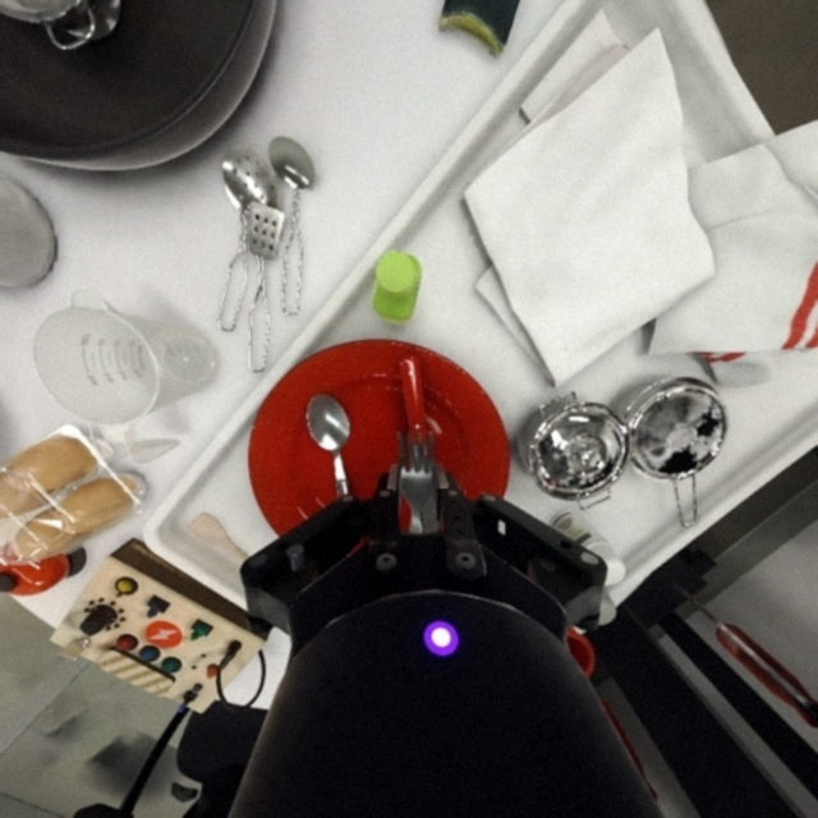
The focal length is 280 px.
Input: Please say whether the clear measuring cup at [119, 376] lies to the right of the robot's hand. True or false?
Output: false
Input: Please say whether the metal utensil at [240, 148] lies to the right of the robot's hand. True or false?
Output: false
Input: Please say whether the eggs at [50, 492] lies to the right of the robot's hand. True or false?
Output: false
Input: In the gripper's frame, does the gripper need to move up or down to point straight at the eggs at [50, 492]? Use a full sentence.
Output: To aim directly at the eggs at [50, 492], the end effector must shift, in its own frame, down.
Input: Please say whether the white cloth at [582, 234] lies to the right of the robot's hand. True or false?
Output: true
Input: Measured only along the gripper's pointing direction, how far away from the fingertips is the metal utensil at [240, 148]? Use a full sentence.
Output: Depth-wise, along the approach, the metal utensil at [240, 148] lies in front of the fingers by 77 mm.
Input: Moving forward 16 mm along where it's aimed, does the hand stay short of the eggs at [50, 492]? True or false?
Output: true
